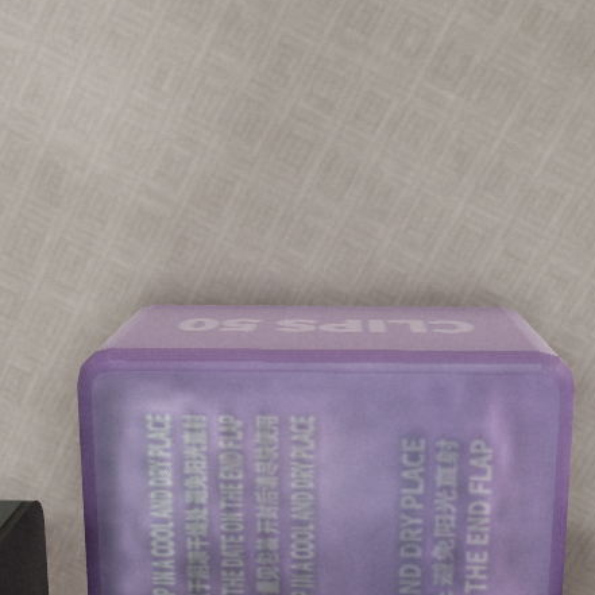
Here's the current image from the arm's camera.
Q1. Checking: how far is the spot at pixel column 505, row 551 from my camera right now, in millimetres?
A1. 129 mm.

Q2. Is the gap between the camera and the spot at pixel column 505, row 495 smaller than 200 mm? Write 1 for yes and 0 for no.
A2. 1

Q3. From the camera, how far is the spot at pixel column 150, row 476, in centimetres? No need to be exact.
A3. 13 cm from the camera.

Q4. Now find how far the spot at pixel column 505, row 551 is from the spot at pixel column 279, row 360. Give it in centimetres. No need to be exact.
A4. It's about 4 cm.

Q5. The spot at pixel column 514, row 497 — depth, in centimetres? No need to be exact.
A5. 13 cm, roughly.

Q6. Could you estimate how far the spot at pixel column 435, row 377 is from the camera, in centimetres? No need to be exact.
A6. About 13 cm from the camera.

